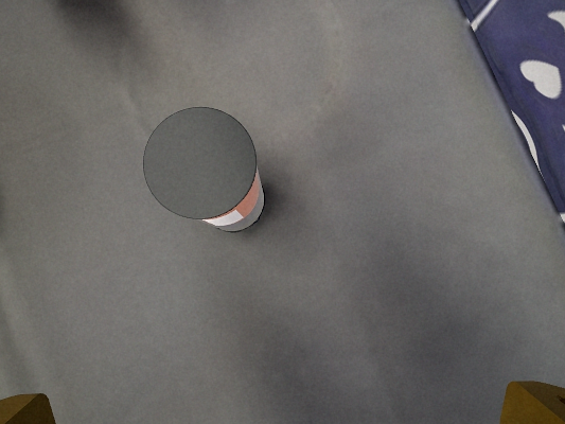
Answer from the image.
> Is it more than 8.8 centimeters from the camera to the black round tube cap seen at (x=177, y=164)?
Yes
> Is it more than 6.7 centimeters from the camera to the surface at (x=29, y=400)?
Yes
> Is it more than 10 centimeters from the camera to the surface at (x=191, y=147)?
Yes
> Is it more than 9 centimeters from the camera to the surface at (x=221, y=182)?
Yes
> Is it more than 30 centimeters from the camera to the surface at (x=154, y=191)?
No
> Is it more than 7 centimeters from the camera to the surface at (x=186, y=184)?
Yes
